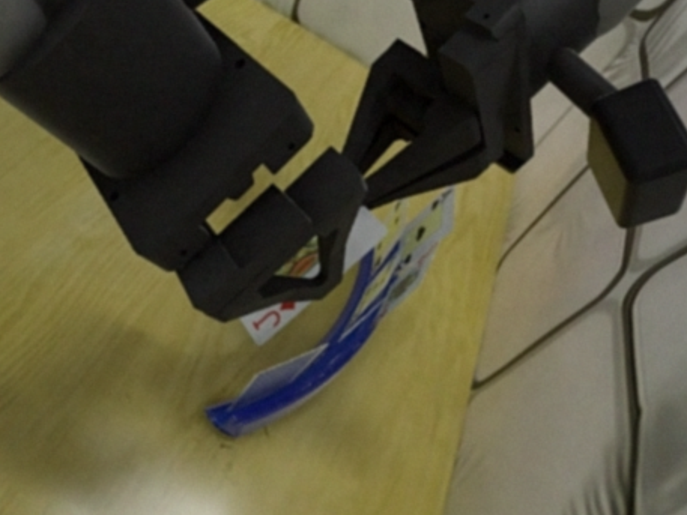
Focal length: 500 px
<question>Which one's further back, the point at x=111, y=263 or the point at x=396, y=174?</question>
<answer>the point at x=111, y=263</answer>
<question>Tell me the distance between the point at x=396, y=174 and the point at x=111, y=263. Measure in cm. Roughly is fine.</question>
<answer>28cm</answer>
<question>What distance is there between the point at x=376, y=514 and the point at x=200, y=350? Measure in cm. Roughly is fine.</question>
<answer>20cm</answer>
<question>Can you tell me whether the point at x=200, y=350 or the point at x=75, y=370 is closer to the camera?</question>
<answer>the point at x=75, y=370</answer>
